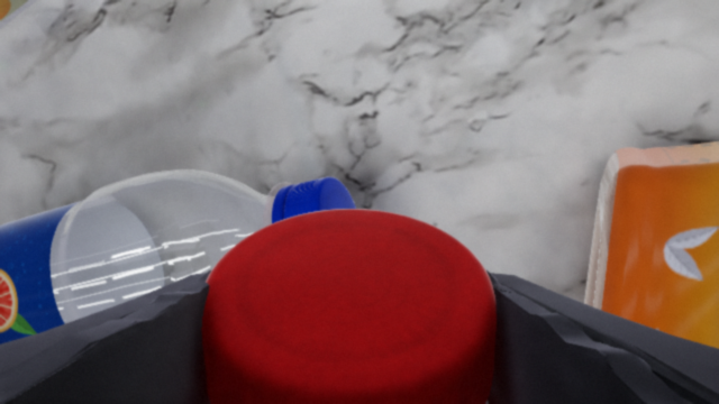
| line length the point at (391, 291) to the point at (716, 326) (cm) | 11.2 |
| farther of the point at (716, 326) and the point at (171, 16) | point at (171, 16) |
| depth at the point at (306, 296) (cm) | 7.7 |
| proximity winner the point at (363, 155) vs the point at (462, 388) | point at (462, 388) |
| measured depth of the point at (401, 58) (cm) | 24.7 |
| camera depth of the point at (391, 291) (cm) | 7.8 |
